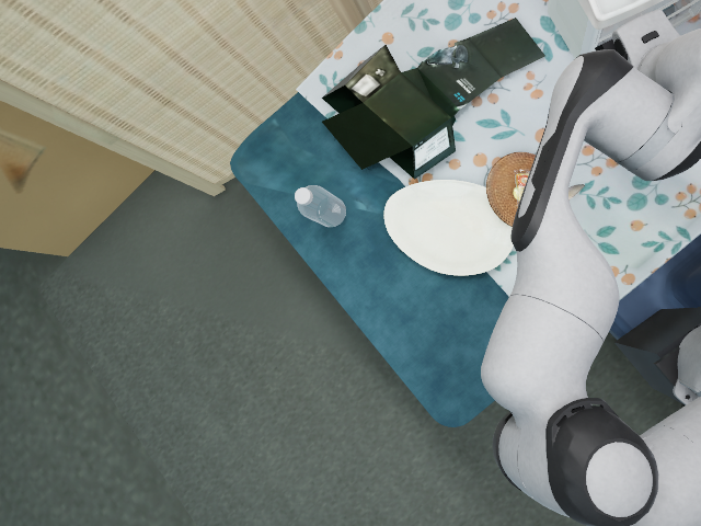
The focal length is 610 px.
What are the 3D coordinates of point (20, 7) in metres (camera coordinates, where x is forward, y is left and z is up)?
(1.061, 0.572, 0.443)

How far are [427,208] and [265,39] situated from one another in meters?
0.592

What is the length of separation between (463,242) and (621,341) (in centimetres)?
58.7

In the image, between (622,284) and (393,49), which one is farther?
(393,49)

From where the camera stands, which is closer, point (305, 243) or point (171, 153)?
point (305, 243)

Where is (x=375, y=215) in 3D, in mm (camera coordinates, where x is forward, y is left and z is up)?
(1242, -50, 97)

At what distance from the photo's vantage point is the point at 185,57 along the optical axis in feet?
4.518

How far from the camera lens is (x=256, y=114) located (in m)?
1.754

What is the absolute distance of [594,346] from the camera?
0.640m

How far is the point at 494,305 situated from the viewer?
3.823 ft

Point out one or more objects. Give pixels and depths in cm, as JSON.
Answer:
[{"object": "dark green cardboard box", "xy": [420, 110], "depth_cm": 113.7}, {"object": "white plate", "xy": [443, 219], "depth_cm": 120.2}, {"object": "clear plastic bottle", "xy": [329, 205], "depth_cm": 114.3}, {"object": "brown woven coaster", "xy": [495, 184], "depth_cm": 115.7}]

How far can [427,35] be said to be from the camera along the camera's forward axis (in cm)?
124.4

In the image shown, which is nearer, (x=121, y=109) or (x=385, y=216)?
(x=385, y=216)

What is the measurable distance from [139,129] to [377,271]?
0.773 m

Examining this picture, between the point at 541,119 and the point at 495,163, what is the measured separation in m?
0.122

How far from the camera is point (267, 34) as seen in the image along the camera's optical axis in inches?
56.10

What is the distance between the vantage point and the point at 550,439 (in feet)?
1.950

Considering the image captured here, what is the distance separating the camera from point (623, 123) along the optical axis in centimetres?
68.8
